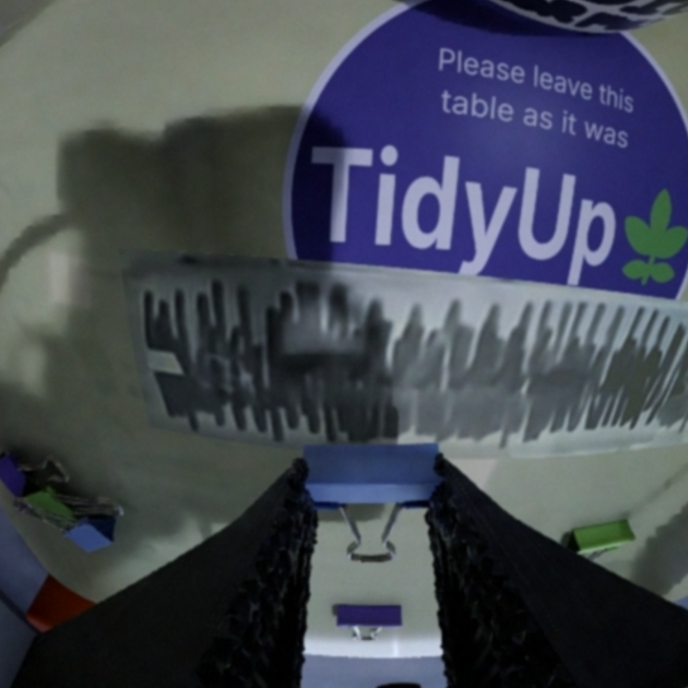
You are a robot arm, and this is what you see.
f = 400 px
What's the depth of the blue clip at (x=338, y=481) in this frame, in meters? Tell me briefly. Answer: The depth of the blue clip at (x=338, y=481) is 0.085 m.
In this photo, does the spot at (x=532, y=211) lie less than 0.07 m from the point the shot was taken from? Yes or no? Answer: No
How distant is the green clip at (x=50, y=499) from the blue clip at (x=338, y=481), in meters? Use a full sentence. Answer: The Euclidean distance from the blue clip at (x=338, y=481) to the green clip at (x=50, y=499) measures 0.151 m.
In this picture, how far from the camera is the green clip at (x=50, y=499), in meters? Tell me briefly. Answer: The green clip at (x=50, y=499) sits 0.141 m from the camera.
For this image, is the camera closer to the spot at (x=391, y=416) or not, when compared with the spot at (x=538, y=92)? Yes or no? Answer: No
What's the distance between the spot at (x=663, y=335) and the spot at (x=538, y=92), in meters? Use a full sentence. Answer: A string stretched from the spot at (x=663, y=335) to the spot at (x=538, y=92) would measure 0.088 m.
